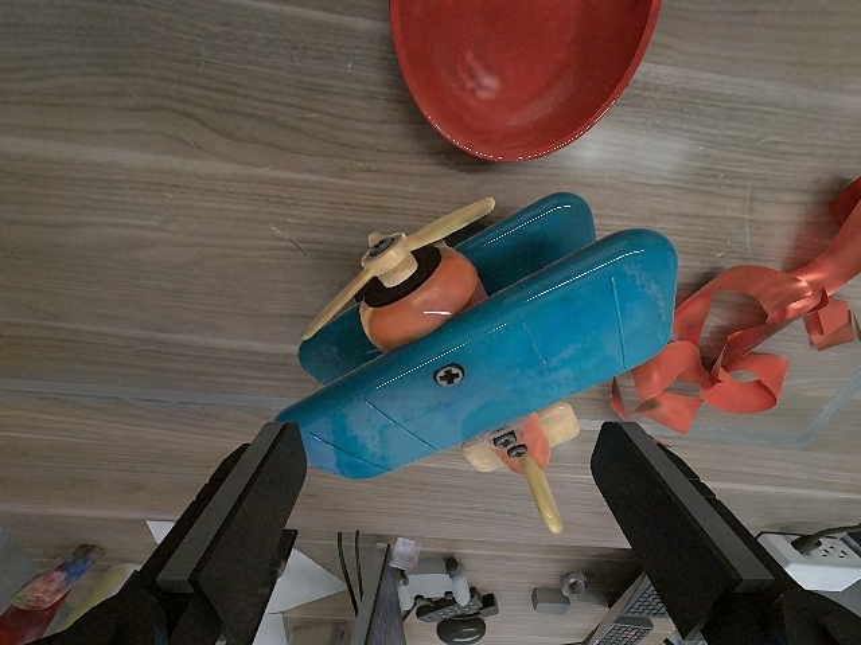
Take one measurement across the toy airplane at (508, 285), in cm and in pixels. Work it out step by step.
Physical size: about 19.6 cm
Opposite edges: (429, 455), (551, 193)
Size in pixels = sqrt((551 - 429)^2 + (455 - 193)^2) = 289 px
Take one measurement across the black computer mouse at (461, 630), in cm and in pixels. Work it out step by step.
Physical size: about 11.4 cm
Opposite edges: (435, 630), (485, 630)
Size in pixels = 485 - 435 = 50 px
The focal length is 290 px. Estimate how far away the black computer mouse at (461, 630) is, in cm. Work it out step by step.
Depth = focal length * physical size / size in pixels = 290 * 11.4 / 50 = 66.1 cm
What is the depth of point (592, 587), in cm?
63.0
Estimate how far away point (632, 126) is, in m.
0.24
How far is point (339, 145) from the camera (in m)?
0.24
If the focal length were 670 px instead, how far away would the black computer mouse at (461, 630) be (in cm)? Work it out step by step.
Depth = focal length * physical size / size in pixels = 670 * 11.4 / 50 = 152.8 cm
